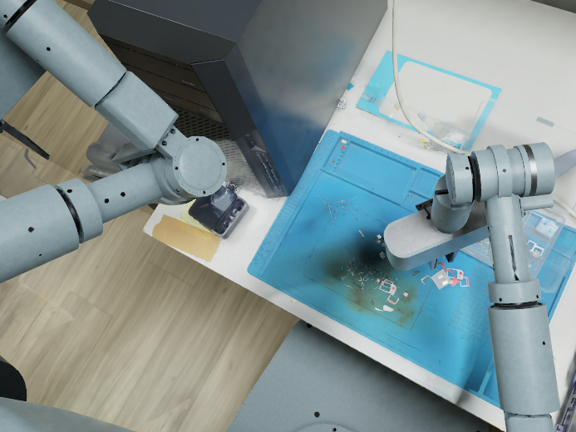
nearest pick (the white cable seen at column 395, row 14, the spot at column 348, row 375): white cable seen at column 395, row 14
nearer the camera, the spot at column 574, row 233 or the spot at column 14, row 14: spot at column 14, row 14
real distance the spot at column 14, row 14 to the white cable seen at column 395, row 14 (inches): 19.4
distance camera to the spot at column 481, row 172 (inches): 20.8
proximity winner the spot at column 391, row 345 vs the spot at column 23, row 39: spot at column 23, row 39
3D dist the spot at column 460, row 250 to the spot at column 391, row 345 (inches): 7.4
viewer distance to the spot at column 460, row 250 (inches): 35.1
